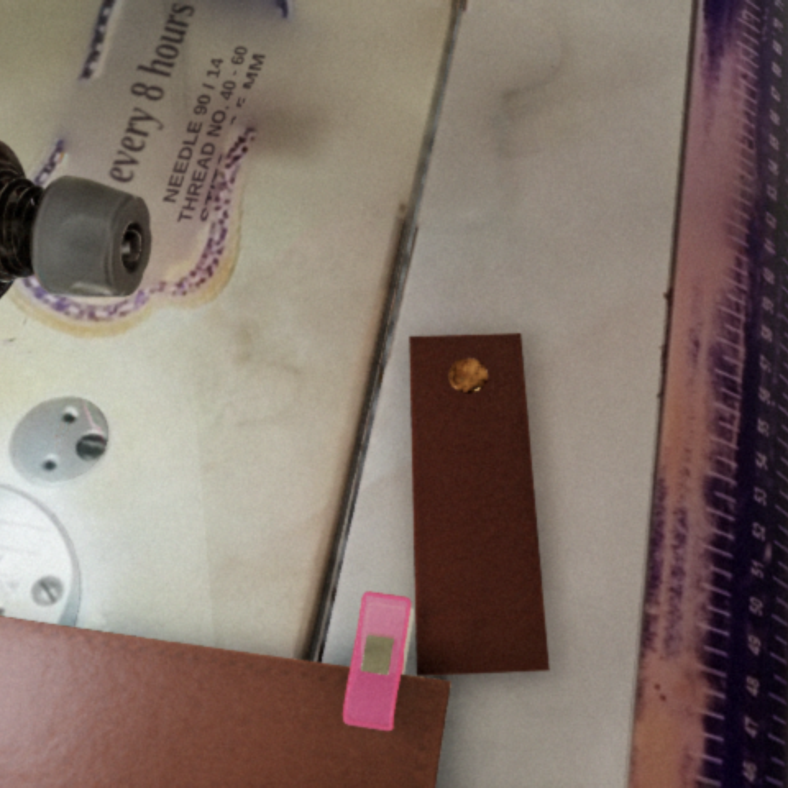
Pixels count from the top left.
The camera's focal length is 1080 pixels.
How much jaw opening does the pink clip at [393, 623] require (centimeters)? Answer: About 1.1 centimeters
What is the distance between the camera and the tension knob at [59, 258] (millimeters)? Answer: About 149 millimeters
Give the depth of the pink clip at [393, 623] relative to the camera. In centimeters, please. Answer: About 23.6 centimeters
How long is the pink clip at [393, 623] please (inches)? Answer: About 1.1 inches
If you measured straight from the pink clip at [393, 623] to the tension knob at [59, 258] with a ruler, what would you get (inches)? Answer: About 4.7 inches
